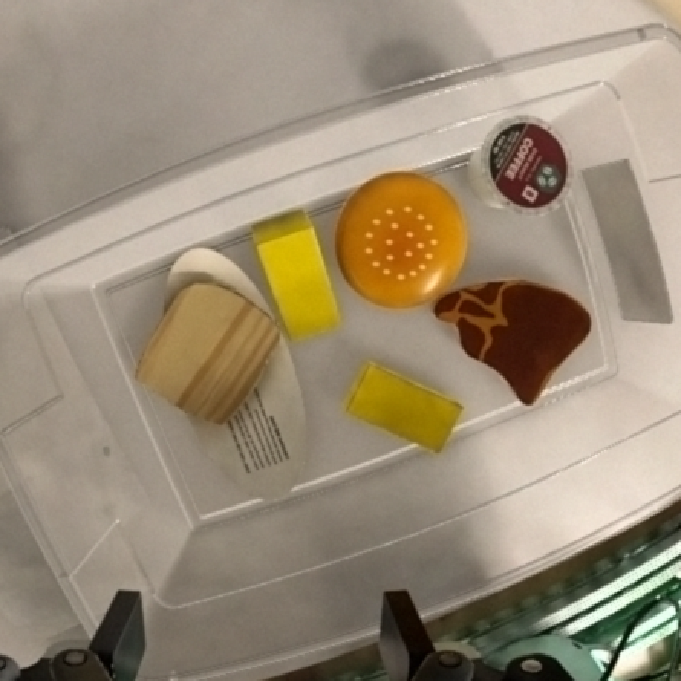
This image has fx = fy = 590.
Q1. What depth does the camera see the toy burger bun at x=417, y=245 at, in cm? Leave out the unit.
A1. 29.7

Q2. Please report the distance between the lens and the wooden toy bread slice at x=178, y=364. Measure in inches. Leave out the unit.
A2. 11.8

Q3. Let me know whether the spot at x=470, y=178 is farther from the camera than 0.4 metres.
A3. no

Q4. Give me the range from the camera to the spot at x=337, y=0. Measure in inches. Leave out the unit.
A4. 11.5

